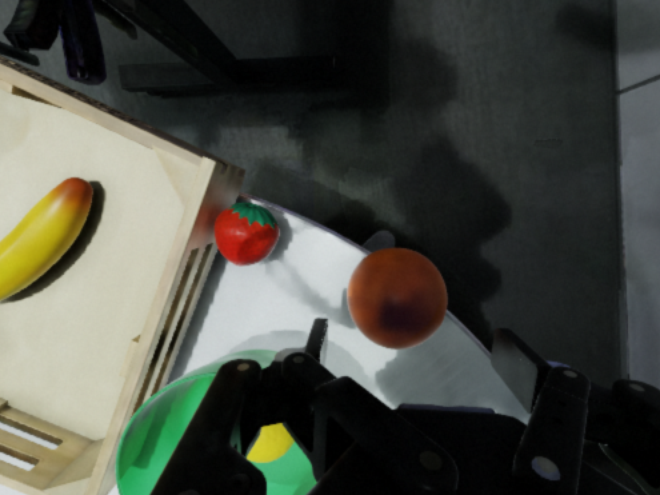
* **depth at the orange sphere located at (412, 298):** 18cm.
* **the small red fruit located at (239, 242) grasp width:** 5cm.
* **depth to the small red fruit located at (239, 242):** 20cm.
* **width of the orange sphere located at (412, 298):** 7cm.
